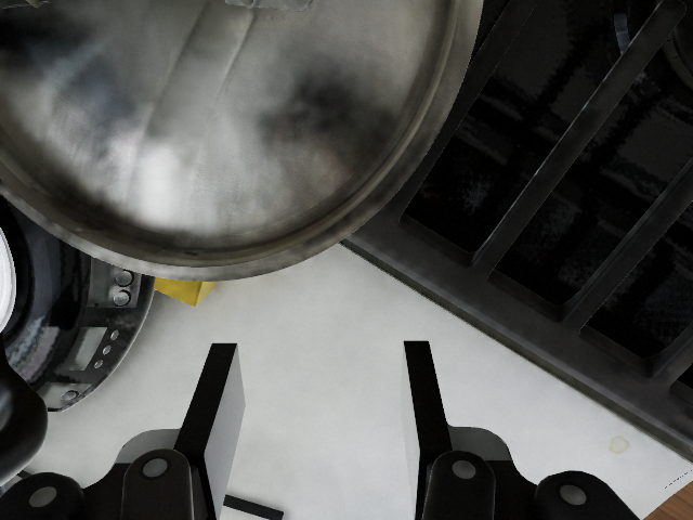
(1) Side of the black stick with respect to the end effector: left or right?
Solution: Looks like left.
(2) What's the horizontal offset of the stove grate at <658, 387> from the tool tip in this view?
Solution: That's 156 mm right.
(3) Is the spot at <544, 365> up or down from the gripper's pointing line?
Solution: Move the gripper down.
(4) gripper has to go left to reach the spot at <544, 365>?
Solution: no
